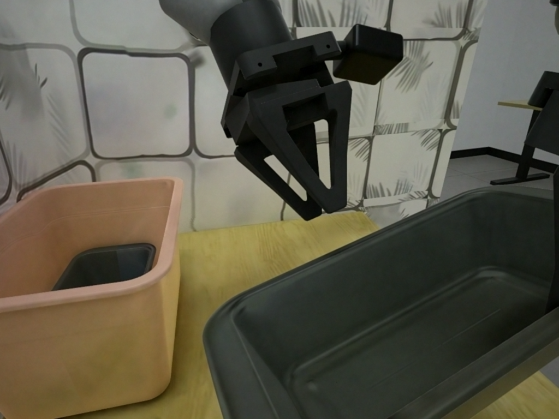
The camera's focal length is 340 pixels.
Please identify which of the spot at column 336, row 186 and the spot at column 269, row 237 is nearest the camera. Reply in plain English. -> Of the two, the spot at column 336, row 186 and the spot at column 269, row 237, the one nearest the camera is the spot at column 336, row 186.
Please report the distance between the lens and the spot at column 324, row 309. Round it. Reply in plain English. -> Looking through the camera, the spot at column 324, row 309 is about 0.23 meters away.
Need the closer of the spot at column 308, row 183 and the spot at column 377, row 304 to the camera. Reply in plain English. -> For the spot at column 308, row 183 versus the spot at column 377, row 304, closer to the camera is the spot at column 308, row 183.
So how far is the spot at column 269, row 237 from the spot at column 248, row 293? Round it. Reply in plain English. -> The spot at column 269, row 237 and the spot at column 248, row 293 are 0.52 meters apart.
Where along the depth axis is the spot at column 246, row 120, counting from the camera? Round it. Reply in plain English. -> Along the camera's viewing axis, the spot at column 246, row 120 is 0.21 meters out.
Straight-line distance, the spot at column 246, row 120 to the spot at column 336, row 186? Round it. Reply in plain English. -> The spot at column 246, row 120 and the spot at column 336, row 186 are 0.07 meters apart.
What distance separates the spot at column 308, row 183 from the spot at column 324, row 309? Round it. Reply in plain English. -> A straight line from the spot at column 308, row 183 to the spot at column 324, row 309 would be 0.09 meters long.
